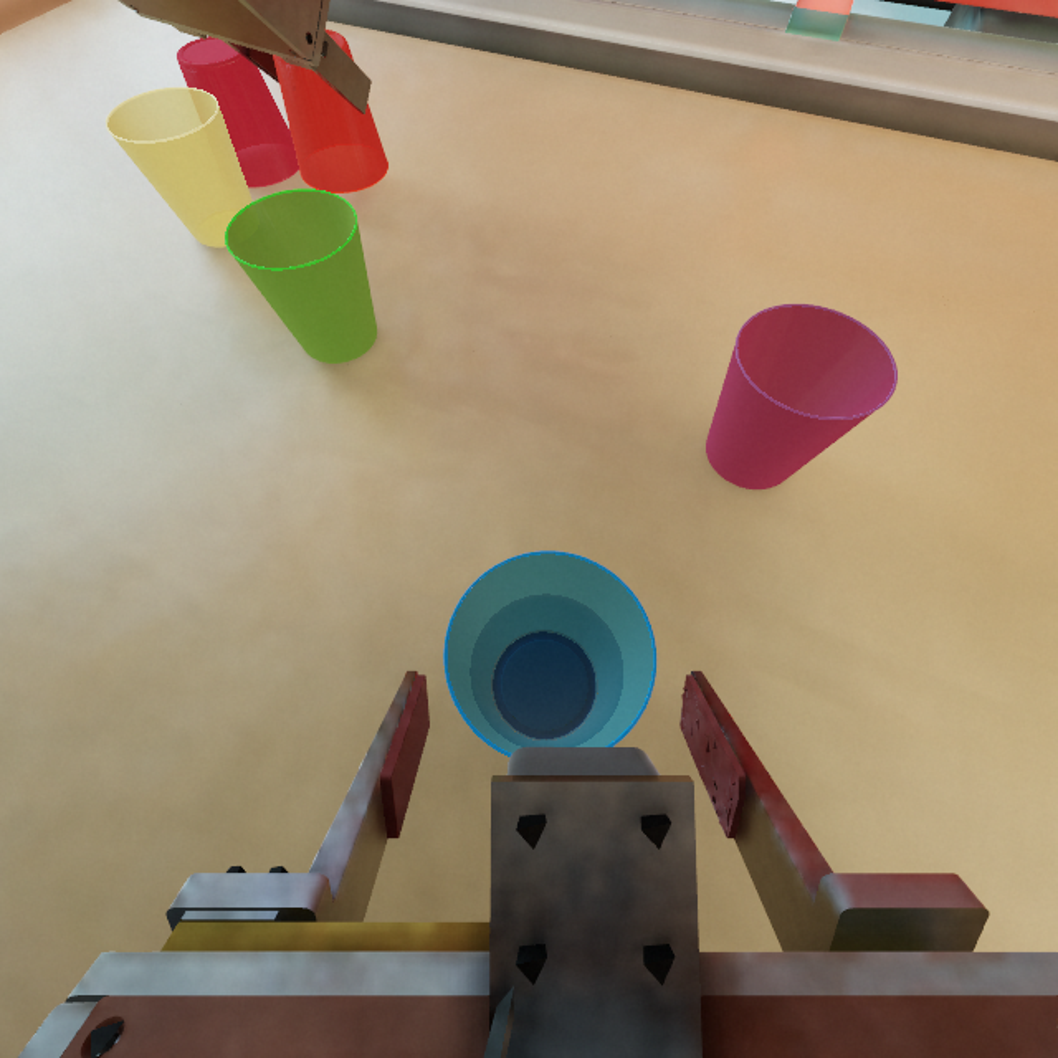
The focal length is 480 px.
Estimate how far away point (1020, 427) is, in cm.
31.7
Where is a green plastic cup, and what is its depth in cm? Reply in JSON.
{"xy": [316, 286], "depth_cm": 28.1}
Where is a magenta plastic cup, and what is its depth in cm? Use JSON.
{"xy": [782, 377], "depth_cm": 28.8}
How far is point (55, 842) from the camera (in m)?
0.216
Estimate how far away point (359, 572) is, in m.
0.273
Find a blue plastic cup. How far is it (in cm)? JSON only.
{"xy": [536, 627], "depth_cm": 21.4}
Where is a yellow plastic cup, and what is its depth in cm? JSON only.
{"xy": [192, 152], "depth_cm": 33.8}
